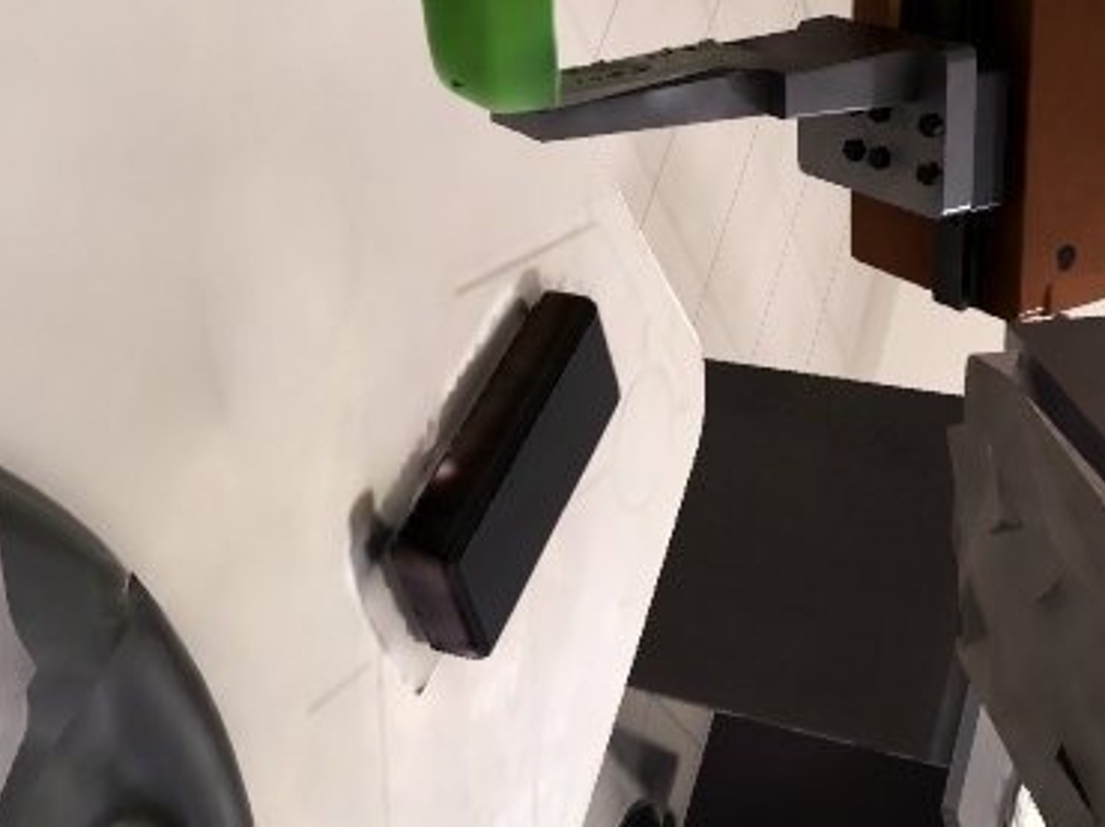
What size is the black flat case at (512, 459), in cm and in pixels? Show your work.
Physical size ~ 14.8 cm
Edges: (424, 633), (593, 302)
Size in the image = sqrt((593 - 424)**2 + (633 - 302)**2) = 372 px
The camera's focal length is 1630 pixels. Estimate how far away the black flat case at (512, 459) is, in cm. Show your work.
Distance = focal length * physical size / size in the image = 1630 * 14.8 / 372 = 64.8 cm
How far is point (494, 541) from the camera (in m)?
0.60
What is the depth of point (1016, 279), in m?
0.27
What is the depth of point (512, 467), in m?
0.61
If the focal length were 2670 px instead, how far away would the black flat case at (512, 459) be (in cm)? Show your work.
Distance = focal length * physical size / size in the image = 2670 * 14.8 / 372 = 106.2 cm
